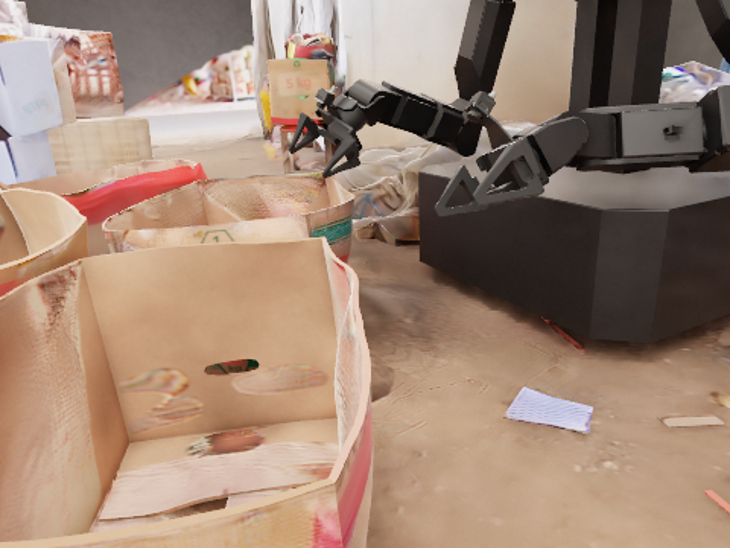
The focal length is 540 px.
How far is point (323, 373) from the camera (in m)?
0.707
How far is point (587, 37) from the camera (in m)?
1.047
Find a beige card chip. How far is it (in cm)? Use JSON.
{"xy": [676, 423], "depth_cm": 69.5}
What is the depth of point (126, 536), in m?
0.224
